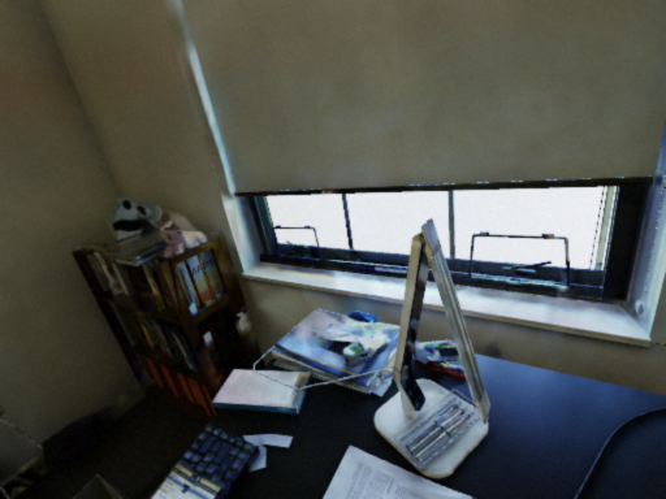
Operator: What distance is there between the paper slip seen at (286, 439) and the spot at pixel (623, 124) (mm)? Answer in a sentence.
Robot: I get 911 mm.
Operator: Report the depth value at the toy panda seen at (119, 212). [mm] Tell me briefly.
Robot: Approximately 1285 mm.
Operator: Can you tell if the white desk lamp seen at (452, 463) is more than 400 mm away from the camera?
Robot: yep
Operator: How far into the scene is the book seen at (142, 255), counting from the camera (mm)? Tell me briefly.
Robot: Close to 1107 mm.
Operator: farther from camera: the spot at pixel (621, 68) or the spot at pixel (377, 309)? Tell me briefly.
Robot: Farther: the spot at pixel (377, 309)
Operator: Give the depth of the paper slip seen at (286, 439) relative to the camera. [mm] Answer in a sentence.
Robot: I'd say 651 mm.
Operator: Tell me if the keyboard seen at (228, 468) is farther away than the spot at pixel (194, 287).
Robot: nope
